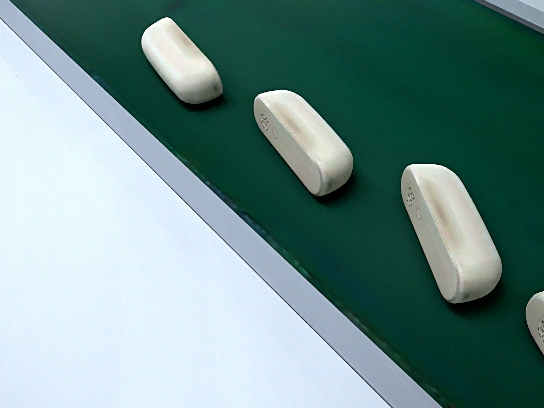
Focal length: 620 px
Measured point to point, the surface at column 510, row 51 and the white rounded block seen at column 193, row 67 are 29.2 centimetres apart.
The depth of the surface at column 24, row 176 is 49.5 centimetres.
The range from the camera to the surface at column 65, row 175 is 49.4 centimetres.
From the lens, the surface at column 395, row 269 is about 42.0 centimetres away.
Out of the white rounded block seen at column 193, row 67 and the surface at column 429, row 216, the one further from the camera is the white rounded block seen at column 193, row 67.
